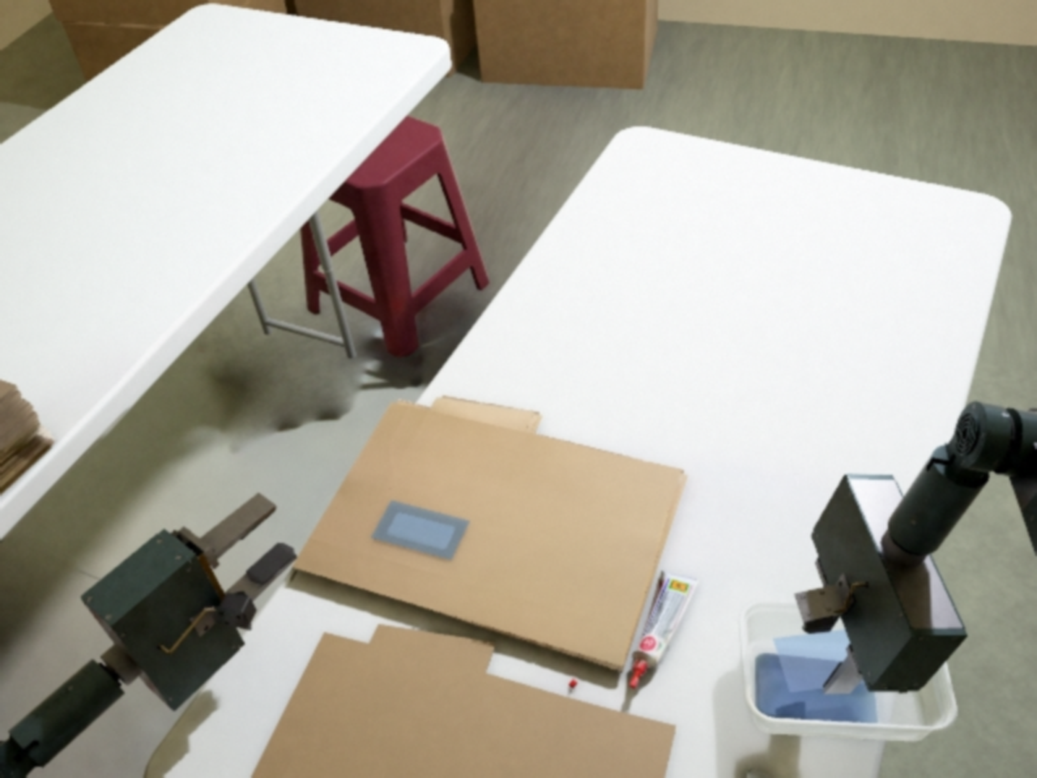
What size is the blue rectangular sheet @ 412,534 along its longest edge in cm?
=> Best guess, 9.3 centimetres.
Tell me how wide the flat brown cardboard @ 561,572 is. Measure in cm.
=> Around 36.0 centimetres, I'd say.
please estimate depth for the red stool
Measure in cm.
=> Around 214.0 centimetres.
